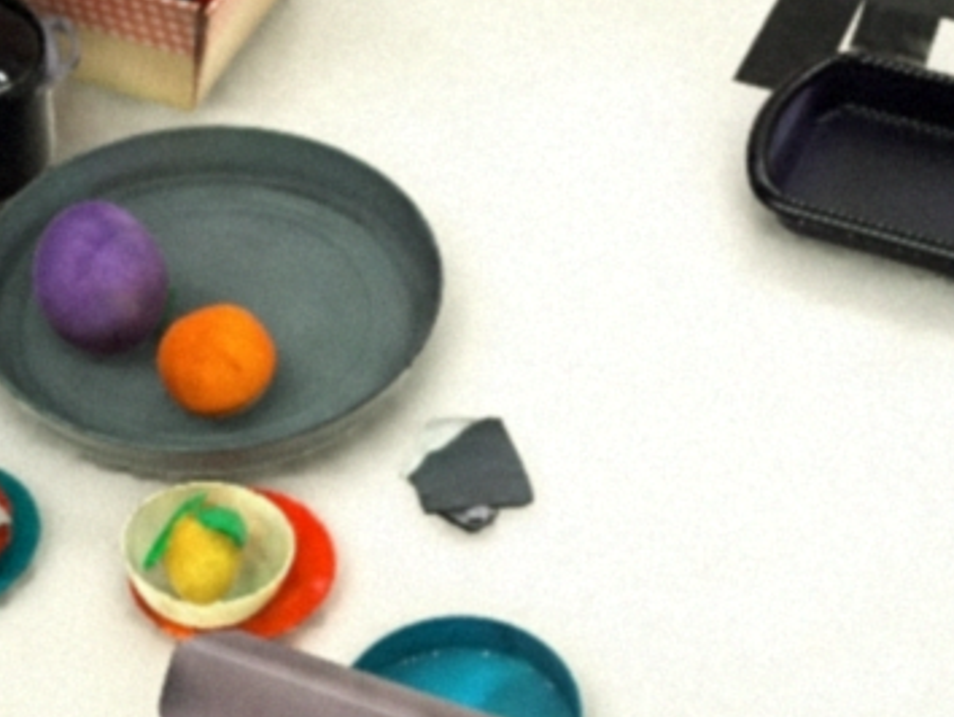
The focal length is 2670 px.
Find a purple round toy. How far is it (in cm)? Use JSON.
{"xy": [130, 289], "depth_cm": 135.4}
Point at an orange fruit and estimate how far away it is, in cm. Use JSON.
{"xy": [219, 376], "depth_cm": 133.9}
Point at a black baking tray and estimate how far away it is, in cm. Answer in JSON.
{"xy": [831, 133], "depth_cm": 154.8}
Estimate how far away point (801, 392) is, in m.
1.397
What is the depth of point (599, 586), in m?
1.298
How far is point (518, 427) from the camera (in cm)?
137.5
